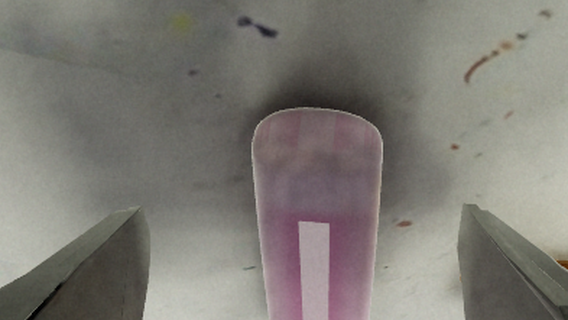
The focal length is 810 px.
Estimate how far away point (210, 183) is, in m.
0.161
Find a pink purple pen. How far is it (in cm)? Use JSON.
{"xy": [311, 281], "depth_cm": 16.3}
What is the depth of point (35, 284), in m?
0.105
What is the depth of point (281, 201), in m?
0.142
